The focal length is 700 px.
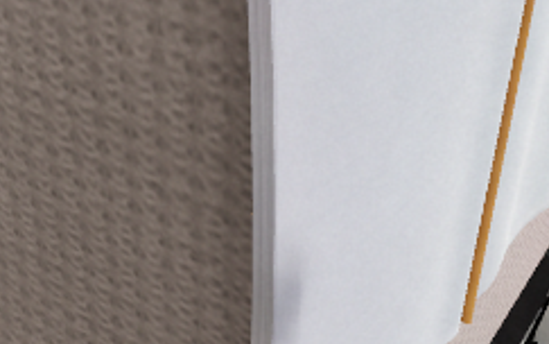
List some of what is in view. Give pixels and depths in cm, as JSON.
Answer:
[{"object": "notebook", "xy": [380, 118], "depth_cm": 15.7}]

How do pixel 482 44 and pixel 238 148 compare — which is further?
pixel 482 44

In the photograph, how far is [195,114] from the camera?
168mm

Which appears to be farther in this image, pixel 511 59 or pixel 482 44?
pixel 511 59

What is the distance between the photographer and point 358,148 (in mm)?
153

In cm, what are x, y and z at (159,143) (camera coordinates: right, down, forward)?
(-2.9, -0.7, 17.9)

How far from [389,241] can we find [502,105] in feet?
0.289

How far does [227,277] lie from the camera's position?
18.4 cm

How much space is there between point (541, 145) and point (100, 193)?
232mm

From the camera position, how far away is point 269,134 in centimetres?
12.8

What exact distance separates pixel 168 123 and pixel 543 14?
0.162m

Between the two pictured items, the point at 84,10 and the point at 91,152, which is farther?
the point at 91,152

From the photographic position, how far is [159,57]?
167 mm

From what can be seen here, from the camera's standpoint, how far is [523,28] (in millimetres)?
237

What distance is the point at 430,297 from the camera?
242mm

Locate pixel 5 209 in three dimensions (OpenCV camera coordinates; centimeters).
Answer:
(-8.8, 1.2, 23.7)

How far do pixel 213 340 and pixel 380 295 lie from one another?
0.048 m

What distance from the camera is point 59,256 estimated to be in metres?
0.228
